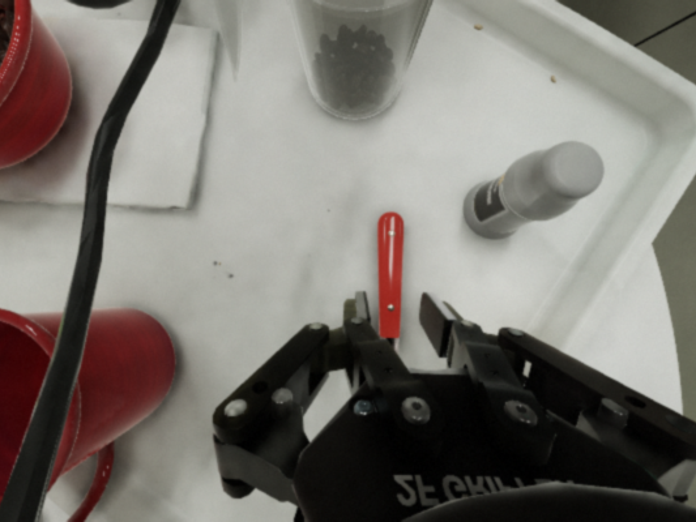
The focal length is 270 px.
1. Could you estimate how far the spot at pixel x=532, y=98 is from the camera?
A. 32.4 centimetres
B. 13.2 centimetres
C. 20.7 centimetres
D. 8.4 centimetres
C.
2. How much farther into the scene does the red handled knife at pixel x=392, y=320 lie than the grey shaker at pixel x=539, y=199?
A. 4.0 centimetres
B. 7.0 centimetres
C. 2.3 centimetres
A.
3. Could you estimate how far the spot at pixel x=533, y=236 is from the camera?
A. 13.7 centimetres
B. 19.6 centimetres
B.
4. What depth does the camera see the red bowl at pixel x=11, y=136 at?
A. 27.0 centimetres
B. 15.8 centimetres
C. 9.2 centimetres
B.
